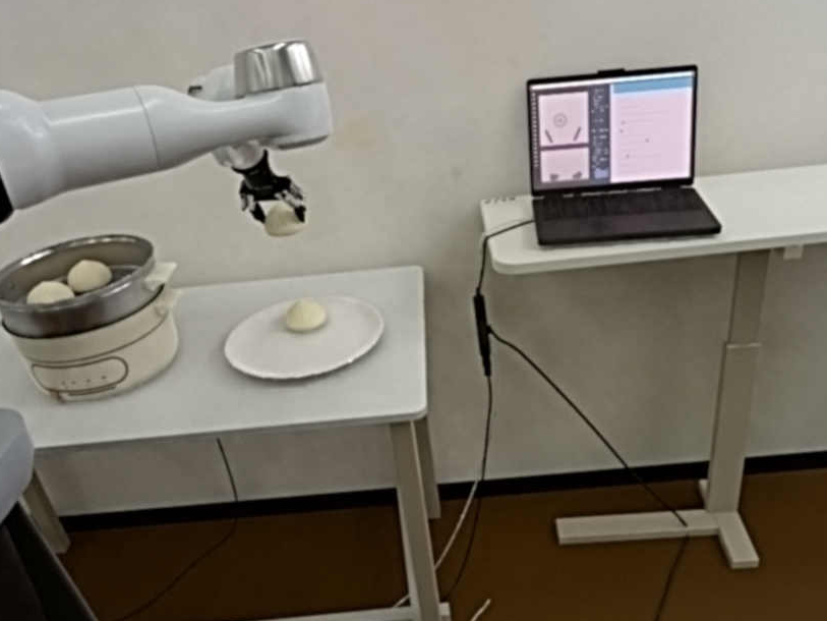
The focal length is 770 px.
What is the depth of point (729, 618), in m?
1.791
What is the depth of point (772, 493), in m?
2.115
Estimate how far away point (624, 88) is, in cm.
158.7
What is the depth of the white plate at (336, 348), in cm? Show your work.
Real span ≈ 31.6 cm
Edges: (224, 352), (382, 321)
Apparent span = √((382 - 224)² + (352 - 321)²) = 161 px
Depth = focal length · real span / apparent span = 770 · 31.6 / 161 = 151.1 cm
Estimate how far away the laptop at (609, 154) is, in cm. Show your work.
Real span ≈ 34.5 cm
Edges: (529, 160), (695, 149)
Apparent span = √((695 - 529)² + (160 - 149)²) = 166 px
Depth = focal length · real span / apparent span = 770 · 34.5 / 166 = 160.0 cm
